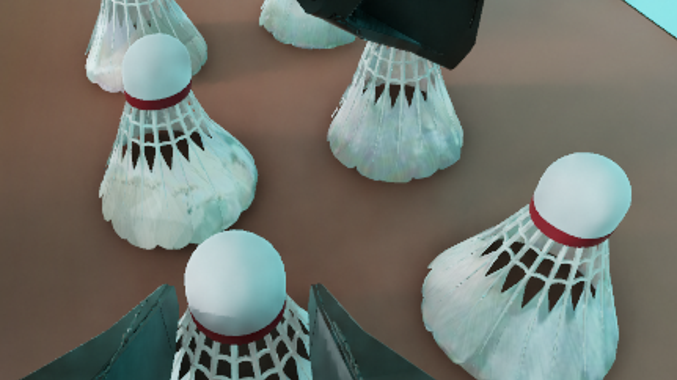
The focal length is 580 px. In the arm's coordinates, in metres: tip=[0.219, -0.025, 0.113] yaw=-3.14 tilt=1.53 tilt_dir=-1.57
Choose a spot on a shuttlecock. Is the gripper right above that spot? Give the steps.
Shuttlecock: pixel (193, 190)
Going straight down, the gripper lands at: (250, 370)
Offset right in the image: about -0.021 m
Offset up in the image: about 0.060 m
Image right, in the arm's axes = (cos(yaw), sin(yaw)) = (cos(-3.14), sin(-3.14)) = (-1.000, -0.002)
Image up, in the arm's axes = (-sin(yaw), cos(yaw)) = (0.002, -1.000)
Move = offset right * image right + offset up * image up = -0.021 * (-1.000, -0.002) + 0.060 * (0.002, -1.000) = (0.021, -0.060) m
Goal = tip + move = (0.219, -0.025) + (0.021, -0.060) = (0.240, -0.085) m
Length of the move = sqrt(0.021^2 + (-0.060)^2) = 0.064 m
Lined up (within 0.02 m)? 0.064 >= 0.02, so no
